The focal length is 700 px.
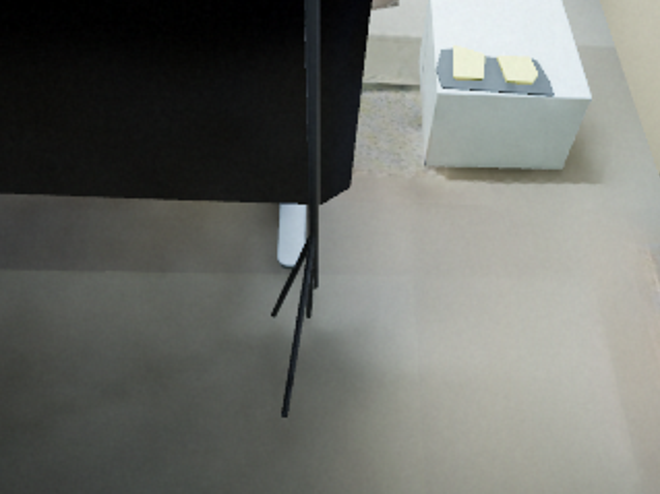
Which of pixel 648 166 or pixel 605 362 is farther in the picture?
pixel 648 166

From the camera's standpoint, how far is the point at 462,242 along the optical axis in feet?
6.59

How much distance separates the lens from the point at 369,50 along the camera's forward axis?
2463mm

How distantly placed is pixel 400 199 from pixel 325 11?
3.233ft

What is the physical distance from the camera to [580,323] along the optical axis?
186.7 cm

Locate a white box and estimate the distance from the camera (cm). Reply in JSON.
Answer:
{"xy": [512, 17], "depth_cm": 209.5}

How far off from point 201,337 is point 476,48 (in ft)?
3.67

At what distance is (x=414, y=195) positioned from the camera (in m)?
2.10

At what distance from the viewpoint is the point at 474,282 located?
193.7 centimetres

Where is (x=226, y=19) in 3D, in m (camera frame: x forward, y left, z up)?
(1.188, 0.174, 0.385)

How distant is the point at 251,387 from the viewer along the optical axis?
1.77 metres

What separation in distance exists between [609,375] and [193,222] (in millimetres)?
1205

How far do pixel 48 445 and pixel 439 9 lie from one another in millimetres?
1575

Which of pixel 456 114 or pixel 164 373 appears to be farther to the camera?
pixel 456 114

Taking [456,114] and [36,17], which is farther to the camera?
[456,114]

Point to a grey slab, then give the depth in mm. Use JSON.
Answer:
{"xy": [481, 75], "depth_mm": 1915}

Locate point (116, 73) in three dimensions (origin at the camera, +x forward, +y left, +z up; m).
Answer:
(1.305, 0.384, 0.317)

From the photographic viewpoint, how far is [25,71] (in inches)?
51.70

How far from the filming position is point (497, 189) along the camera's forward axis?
212.1 cm
